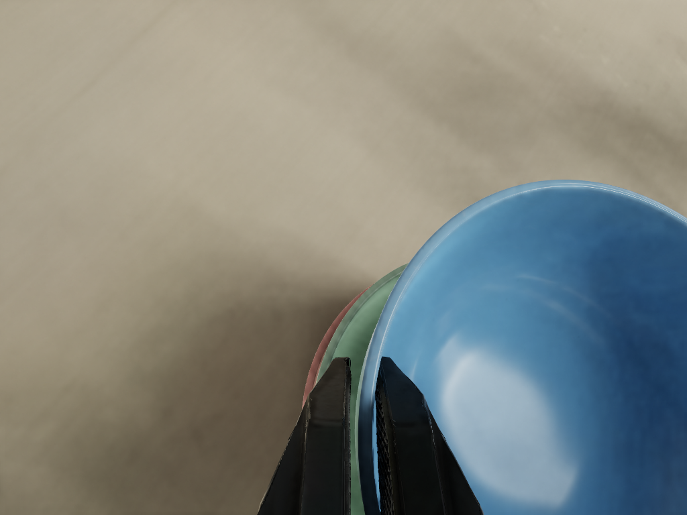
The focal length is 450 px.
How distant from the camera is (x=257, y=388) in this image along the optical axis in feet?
0.745

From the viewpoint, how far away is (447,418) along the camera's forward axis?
151 millimetres

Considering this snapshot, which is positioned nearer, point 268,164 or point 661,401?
point 661,401

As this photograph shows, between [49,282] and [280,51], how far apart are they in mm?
185

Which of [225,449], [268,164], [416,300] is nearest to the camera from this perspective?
[416,300]

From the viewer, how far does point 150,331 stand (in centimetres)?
22.2

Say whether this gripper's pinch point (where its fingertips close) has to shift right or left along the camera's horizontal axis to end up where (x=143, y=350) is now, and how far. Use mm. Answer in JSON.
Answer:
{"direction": "left", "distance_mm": 103}

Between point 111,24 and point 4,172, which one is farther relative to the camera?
point 111,24

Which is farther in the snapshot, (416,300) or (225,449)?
(225,449)

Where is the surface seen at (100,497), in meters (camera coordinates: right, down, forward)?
(-0.107, 0.106, 0.200)

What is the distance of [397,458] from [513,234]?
0.292ft

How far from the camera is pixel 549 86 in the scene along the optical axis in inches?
12.96

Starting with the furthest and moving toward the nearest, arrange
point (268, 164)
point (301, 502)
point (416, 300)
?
1. point (268, 164)
2. point (416, 300)
3. point (301, 502)

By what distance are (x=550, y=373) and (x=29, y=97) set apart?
28.2cm

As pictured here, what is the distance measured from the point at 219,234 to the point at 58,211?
79 millimetres

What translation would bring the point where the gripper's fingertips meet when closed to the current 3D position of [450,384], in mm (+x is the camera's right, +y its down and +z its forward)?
(30, 19, 42)

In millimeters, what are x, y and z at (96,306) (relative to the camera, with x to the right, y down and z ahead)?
(-119, 24, 220)

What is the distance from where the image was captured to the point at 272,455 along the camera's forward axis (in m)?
0.220

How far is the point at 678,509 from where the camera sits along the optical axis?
0.466 ft

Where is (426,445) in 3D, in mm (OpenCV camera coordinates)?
(15, 33, 80)

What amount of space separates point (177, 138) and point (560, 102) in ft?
0.868

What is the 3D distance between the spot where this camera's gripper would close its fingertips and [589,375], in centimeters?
9.9

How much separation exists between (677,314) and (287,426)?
170mm

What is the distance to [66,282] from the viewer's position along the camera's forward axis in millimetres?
219

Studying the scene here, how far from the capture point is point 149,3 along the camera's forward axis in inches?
10.65

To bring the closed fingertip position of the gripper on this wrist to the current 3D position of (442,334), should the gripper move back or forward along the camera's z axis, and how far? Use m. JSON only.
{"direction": "forward", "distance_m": 0.042}

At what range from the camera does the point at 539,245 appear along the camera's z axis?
0.491 ft
